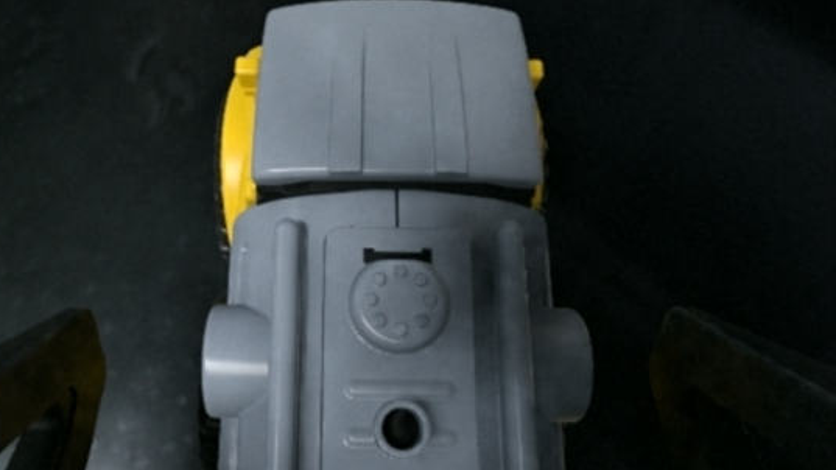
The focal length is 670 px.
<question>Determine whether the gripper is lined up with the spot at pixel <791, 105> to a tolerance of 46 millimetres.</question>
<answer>no</answer>
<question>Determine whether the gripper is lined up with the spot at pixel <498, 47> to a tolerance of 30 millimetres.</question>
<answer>no</answer>
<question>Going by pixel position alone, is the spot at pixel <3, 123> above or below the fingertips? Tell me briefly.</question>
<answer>The spot at pixel <3, 123> appears above the fingertips in the image.</answer>
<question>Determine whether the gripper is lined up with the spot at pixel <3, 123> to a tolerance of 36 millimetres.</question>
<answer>no</answer>
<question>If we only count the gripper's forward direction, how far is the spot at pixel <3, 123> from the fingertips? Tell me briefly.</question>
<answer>Close to 69 millimetres.</answer>
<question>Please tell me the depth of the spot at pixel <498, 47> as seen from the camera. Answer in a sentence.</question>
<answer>That's 90 millimetres.</answer>
